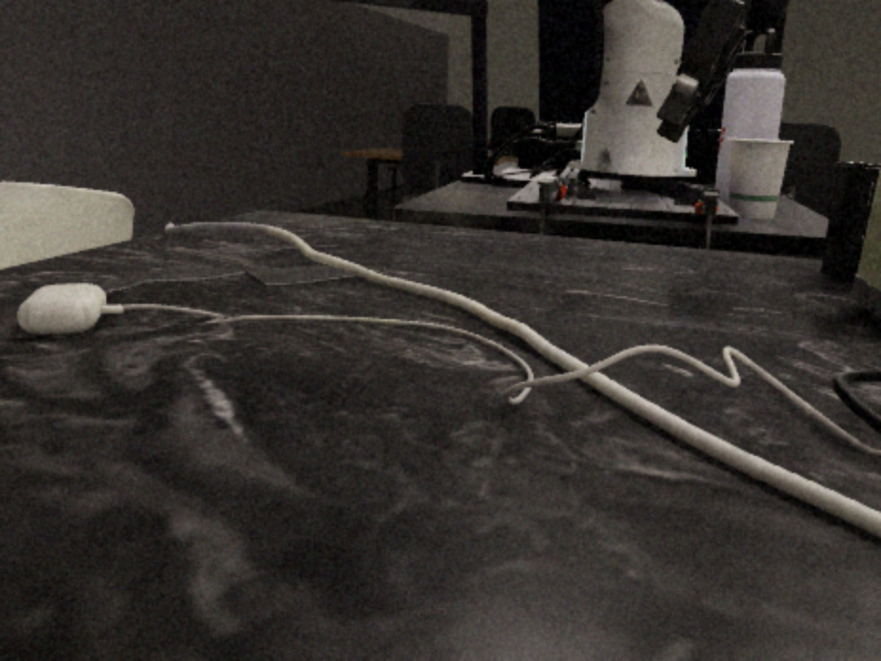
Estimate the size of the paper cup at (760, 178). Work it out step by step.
Actual span ≈ 11.0 cm
Endpoints: (760, 139), (760, 218)
Span in the image = 218 - 139 = 79 px
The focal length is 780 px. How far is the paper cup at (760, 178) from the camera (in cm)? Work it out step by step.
Depth = focal length × actual span / span in the image = 780 × 11.0 / 79 = 108.6 cm
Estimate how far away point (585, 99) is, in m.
1.627
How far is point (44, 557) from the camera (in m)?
0.254
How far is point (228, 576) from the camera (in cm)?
24.9
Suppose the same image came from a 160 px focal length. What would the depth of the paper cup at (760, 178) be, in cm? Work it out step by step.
Depth = focal length × actual span / span in the image = 160 × 11.0 / 79 = 22.3 cm
